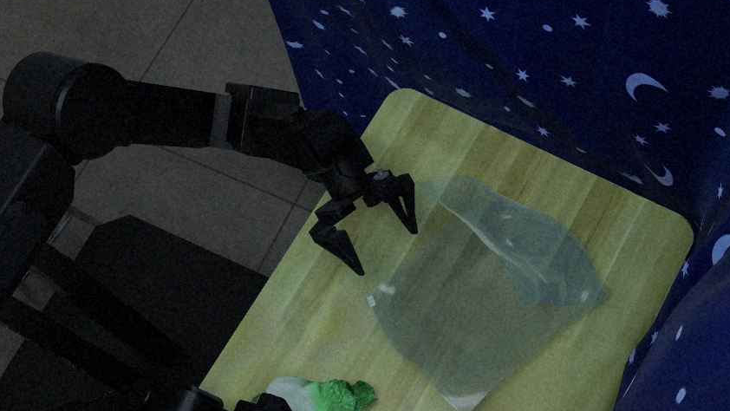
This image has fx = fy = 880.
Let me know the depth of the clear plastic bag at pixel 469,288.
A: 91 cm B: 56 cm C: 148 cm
C
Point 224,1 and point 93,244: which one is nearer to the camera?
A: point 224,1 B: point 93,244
B
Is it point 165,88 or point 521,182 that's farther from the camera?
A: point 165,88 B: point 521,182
B
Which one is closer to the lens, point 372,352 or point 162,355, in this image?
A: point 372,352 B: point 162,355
A
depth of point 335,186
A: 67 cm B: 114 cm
B
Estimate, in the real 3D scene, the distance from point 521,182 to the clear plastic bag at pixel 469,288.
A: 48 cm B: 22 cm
B
